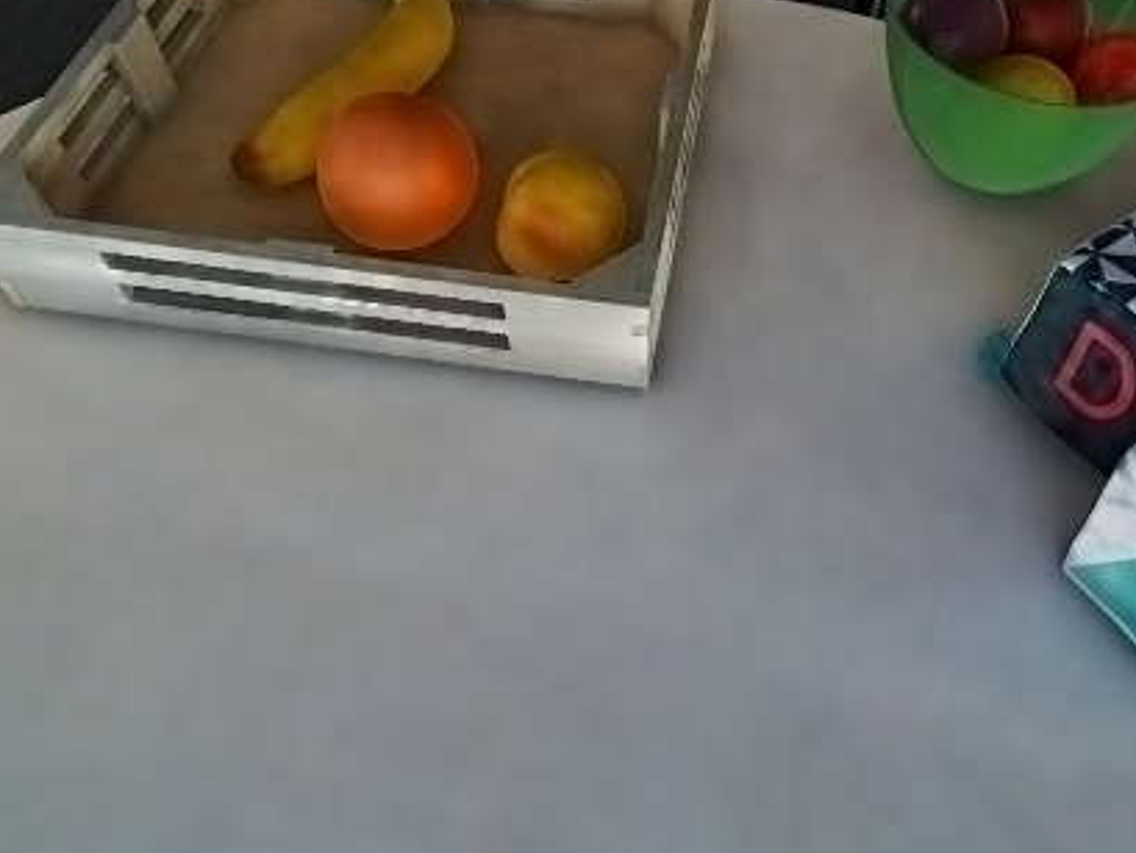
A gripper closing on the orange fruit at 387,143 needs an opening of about 7.1 centimeters.
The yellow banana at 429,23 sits 53.8 centimeters from the camera.
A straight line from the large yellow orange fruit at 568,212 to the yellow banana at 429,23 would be 18.4 centimeters long.
